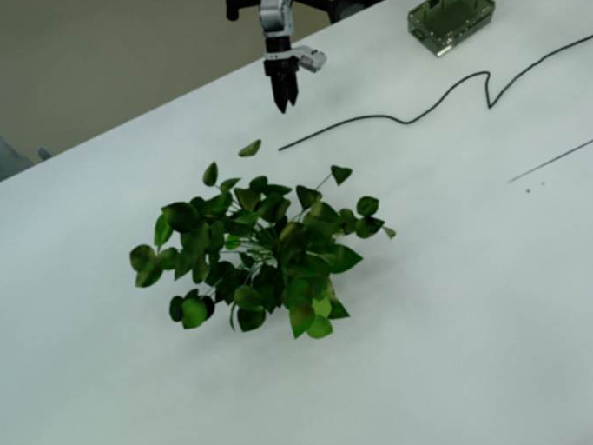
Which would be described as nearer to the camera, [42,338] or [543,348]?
[543,348]

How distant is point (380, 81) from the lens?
1.143 metres

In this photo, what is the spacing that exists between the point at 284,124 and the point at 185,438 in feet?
2.224

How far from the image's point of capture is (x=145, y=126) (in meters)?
1.212

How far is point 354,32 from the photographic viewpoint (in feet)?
3.986

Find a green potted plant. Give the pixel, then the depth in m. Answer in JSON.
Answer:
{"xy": [291, 247], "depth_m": 0.711}

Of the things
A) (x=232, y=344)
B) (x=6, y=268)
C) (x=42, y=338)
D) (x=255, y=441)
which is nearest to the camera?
(x=255, y=441)

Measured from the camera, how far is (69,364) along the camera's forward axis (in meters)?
1.002

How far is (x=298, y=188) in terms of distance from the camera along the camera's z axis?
0.914m

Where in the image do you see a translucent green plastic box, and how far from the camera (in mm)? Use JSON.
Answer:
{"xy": [447, 18], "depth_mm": 1105}

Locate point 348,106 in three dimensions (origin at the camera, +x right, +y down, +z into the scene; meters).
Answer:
(0.118, -0.261, 1.131)

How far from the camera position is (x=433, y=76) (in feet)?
3.683

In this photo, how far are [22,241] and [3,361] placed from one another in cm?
26.6

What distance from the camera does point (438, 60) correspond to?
3.735 ft

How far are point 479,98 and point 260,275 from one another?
64.1cm

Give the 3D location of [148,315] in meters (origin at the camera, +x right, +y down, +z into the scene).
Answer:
(-0.296, 0.188, 1.013)

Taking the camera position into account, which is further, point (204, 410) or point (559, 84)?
point (559, 84)

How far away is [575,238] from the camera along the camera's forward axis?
92.1cm

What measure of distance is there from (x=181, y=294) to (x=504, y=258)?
24.96 inches
